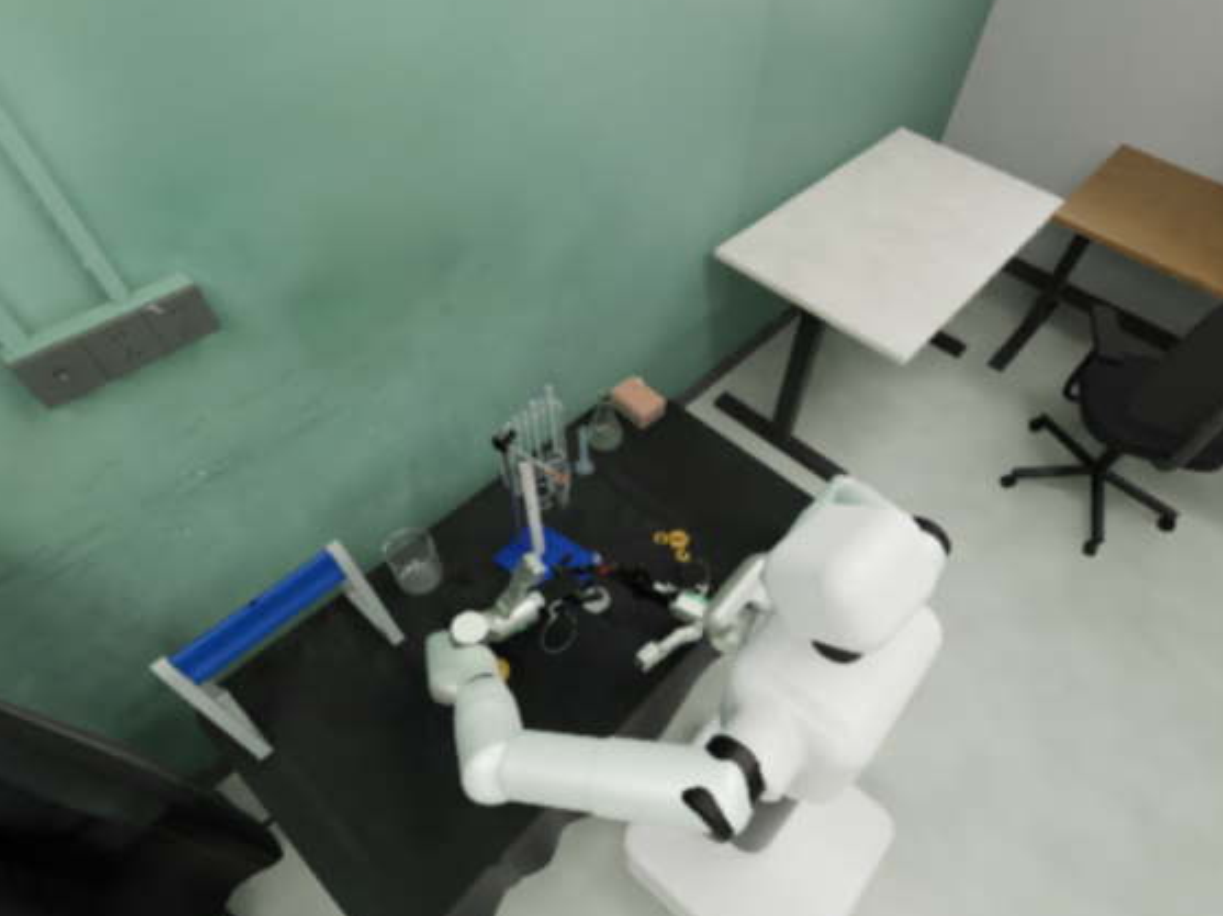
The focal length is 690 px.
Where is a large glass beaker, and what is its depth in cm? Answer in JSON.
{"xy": [413, 561], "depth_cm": 133.7}
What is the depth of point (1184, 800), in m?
2.015
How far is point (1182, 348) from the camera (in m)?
1.845
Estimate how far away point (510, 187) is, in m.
1.457
